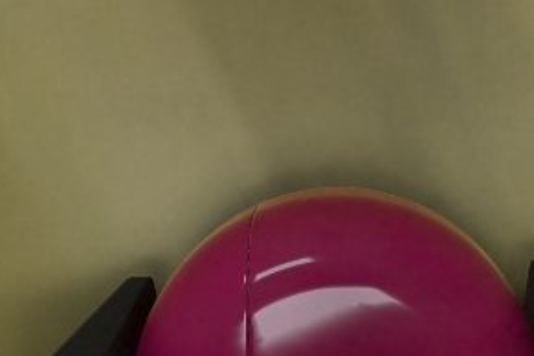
Tell me the distance from the viewpoint to point 316,90.
1: 11.8 cm
2: 3.9 cm
3: 8.2 cm
4: 5.7 cm
1
L/R offset to point 316,90 from the tips?
left: 0.3 cm
